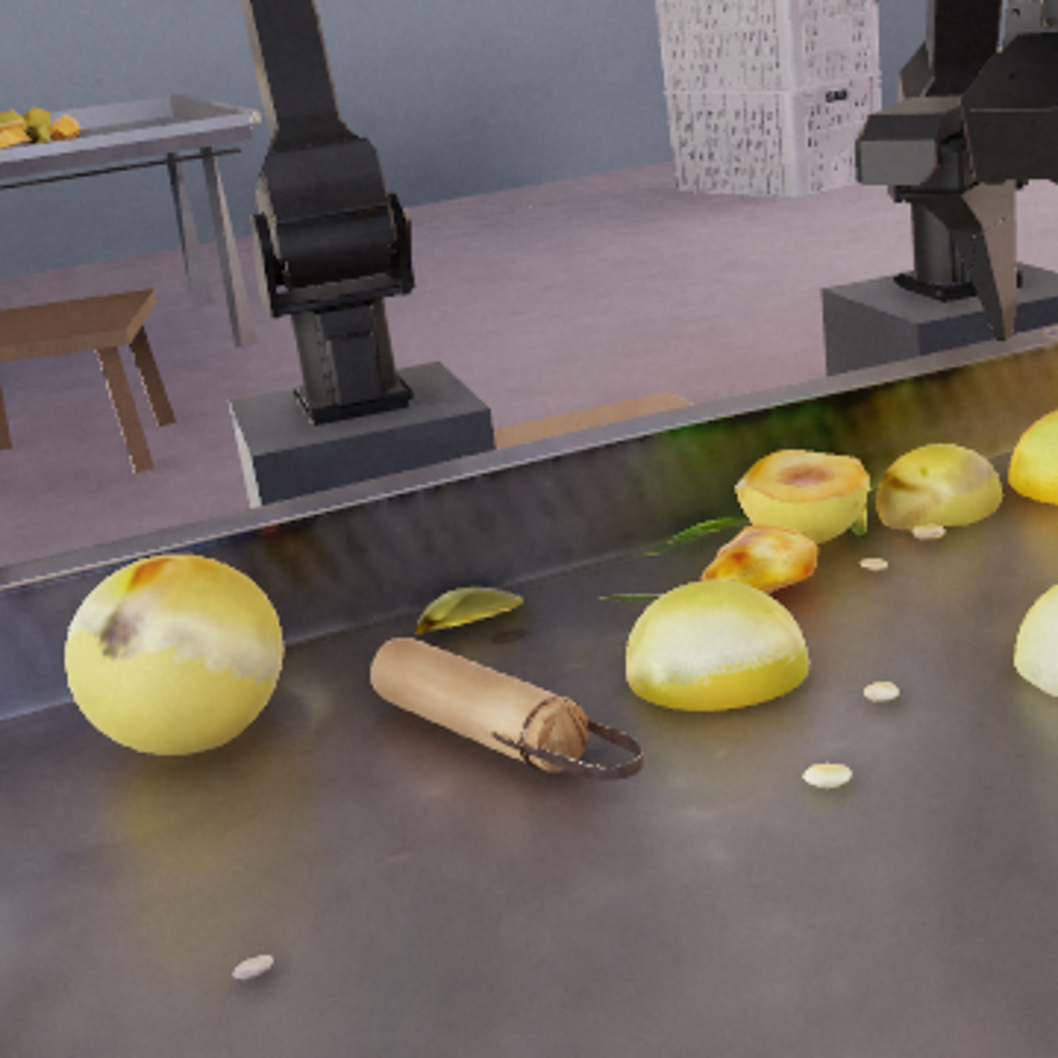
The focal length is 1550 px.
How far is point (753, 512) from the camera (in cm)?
62.9
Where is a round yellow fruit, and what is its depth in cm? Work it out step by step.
Pixel: (148, 639)
Endpoints: (64, 655), (281, 655)
Span in the image = 281 - 64 = 217 px
Real span: about 7.0 cm
Distance = focal length * real span / span in the image = 1550 * 7.0 / 217 = 50.0 cm
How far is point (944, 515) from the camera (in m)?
0.640
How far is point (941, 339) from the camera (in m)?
0.985
